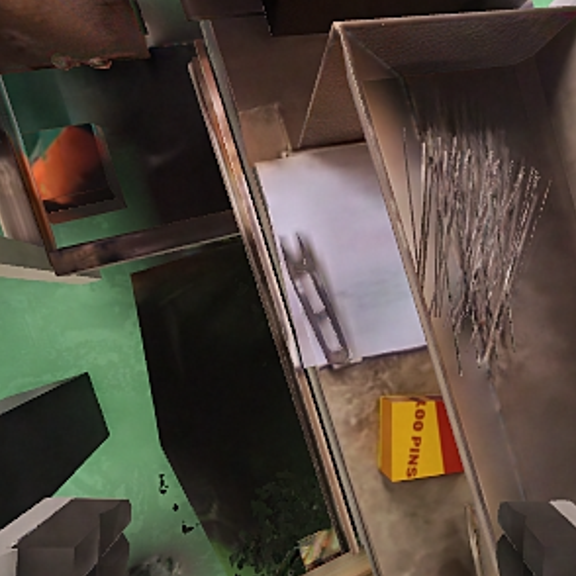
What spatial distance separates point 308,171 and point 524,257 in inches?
6.59

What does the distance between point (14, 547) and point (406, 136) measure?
0.225m

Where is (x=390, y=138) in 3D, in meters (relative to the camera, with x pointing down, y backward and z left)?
(-0.088, -0.209, -0.067)

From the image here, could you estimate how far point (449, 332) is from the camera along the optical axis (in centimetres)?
20.7

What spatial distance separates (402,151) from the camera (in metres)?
0.209

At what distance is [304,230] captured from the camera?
28.7 centimetres

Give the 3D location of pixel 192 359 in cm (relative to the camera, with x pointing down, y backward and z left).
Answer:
(14.2, -79.6, 15.5)

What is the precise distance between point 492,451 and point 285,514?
0.412 m

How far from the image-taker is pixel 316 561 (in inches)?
12.30

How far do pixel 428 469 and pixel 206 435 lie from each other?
0.600 metres

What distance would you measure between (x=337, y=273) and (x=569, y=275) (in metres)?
0.166

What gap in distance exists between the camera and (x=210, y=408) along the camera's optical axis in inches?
30.82

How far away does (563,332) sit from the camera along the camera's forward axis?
8.52 inches

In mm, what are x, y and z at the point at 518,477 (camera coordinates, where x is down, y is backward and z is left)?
(119, -207, -151)

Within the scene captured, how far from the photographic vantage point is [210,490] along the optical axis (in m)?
0.824

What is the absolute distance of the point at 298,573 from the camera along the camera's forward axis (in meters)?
0.508

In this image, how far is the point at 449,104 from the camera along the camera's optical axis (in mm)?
214
